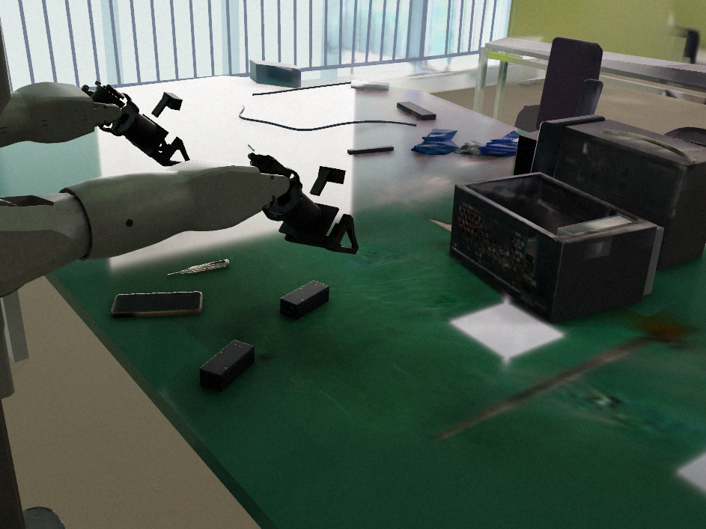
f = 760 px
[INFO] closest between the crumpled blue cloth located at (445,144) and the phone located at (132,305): The phone.
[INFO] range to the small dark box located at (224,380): 1.24 m.
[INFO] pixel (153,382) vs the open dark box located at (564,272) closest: Pixel (153,382).
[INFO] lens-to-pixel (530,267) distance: 1.64 m.
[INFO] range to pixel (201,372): 1.24 m.
